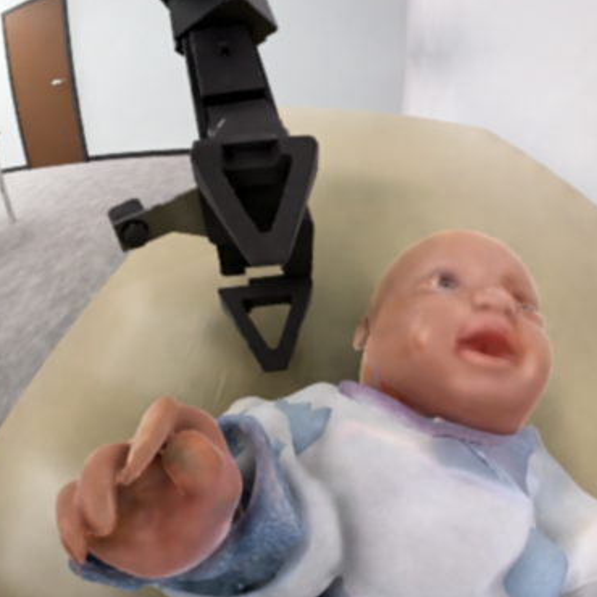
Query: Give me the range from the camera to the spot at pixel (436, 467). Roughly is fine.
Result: 0.11 m.
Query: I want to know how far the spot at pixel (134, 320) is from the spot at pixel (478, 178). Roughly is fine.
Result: 0.67 m.
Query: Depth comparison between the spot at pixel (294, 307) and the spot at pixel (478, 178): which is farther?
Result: The spot at pixel (478, 178).
